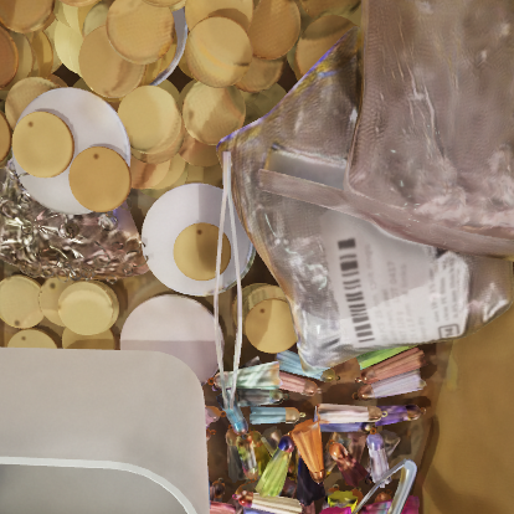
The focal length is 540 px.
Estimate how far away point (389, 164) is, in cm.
19.6
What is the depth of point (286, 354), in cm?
25.8
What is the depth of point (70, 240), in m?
0.241
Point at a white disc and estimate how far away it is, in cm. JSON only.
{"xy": [88, 117], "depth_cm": 22.2}
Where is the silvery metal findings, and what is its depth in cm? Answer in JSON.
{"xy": [93, 245], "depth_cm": 24.1}
